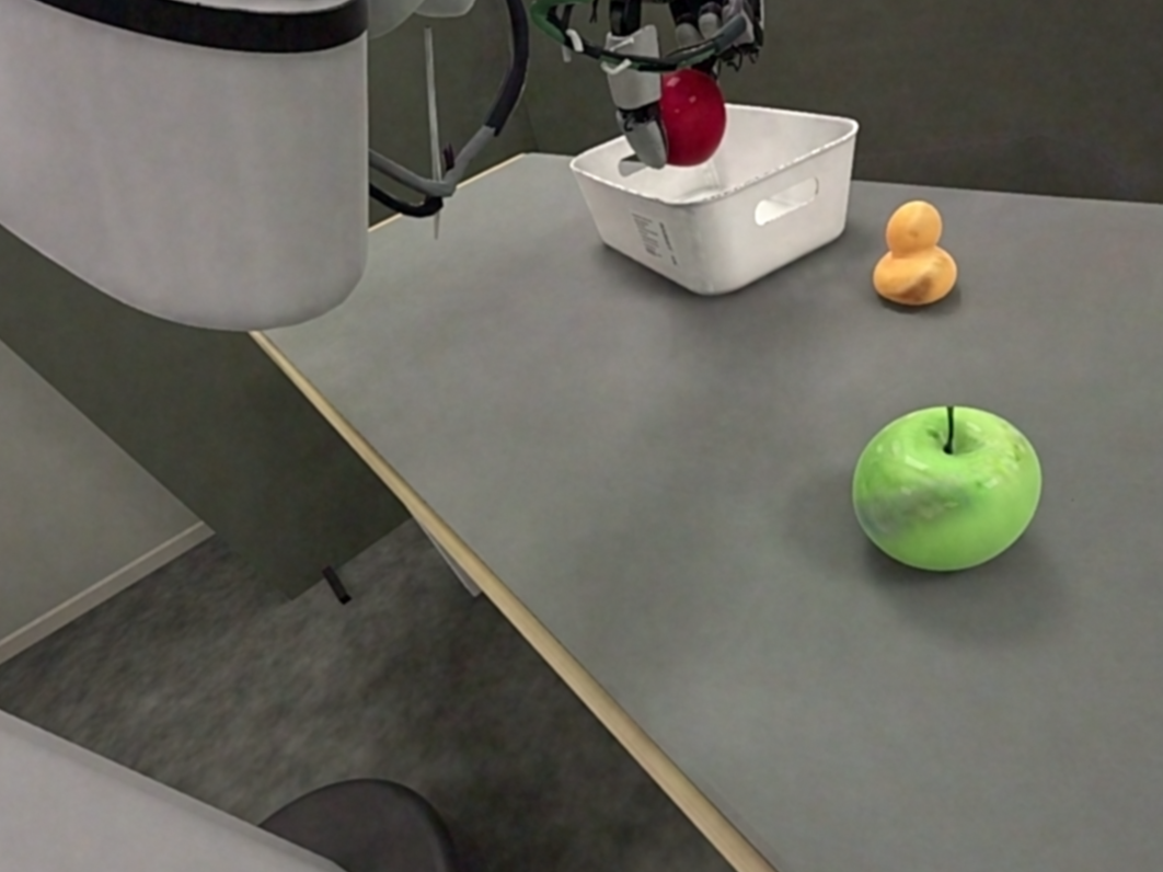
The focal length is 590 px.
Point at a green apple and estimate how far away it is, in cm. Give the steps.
Location: (943, 495)
Edge pixels: (947, 406), (947, 569)
Apparent span = 569 - 406 = 163 px
Physical span ≈ 7.6 cm
Distance = focal length · physical span / apparent span = 590 · 7.6 / 163 = 27.5 cm
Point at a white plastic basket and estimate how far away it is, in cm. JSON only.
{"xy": [716, 242], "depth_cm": 51.7}
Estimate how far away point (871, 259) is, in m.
0.543
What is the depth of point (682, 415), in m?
0.443
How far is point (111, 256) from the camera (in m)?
0.128
